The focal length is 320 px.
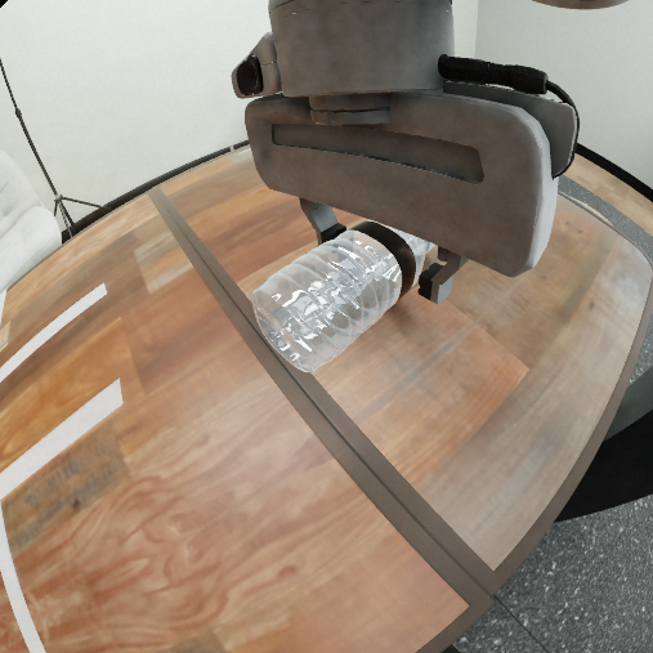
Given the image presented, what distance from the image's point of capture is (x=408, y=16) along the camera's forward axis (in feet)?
0.265

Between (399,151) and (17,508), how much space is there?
0.363 m

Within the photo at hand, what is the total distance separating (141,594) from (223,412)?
132mm

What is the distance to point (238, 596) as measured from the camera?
0.409ft

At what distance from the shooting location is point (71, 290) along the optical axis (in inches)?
11.62

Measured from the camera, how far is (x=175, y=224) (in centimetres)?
34.1

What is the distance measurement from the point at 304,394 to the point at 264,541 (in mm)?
92

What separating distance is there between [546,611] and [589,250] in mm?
899

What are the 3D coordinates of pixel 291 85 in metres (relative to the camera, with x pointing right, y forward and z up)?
(-0.016, 0.117, 0.108)

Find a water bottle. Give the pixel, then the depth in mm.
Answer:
(374, 276), 185 mm

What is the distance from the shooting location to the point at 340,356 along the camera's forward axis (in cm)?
21.4

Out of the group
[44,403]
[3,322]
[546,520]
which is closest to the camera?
[546,520]

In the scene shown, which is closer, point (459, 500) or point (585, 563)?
point (459, 500)

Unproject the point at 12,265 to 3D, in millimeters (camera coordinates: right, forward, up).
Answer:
(-1383, 934, 285)

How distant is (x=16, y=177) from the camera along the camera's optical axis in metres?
0.957

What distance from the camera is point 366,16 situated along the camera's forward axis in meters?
0.081

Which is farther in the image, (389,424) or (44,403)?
(44,403)

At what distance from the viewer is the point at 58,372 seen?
0.737 ft
